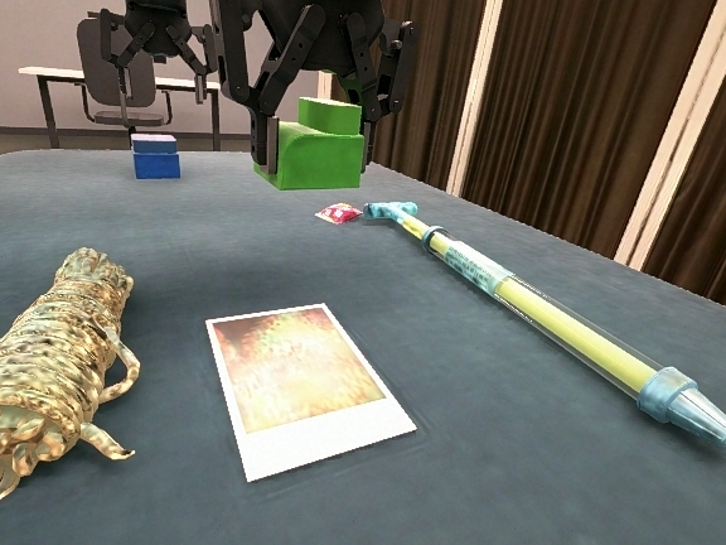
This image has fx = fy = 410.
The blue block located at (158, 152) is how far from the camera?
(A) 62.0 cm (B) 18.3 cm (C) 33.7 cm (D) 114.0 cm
(A)
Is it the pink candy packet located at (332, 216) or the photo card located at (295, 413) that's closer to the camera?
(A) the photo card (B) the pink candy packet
(A)
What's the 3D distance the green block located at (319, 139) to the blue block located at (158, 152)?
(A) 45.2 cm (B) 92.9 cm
(A)
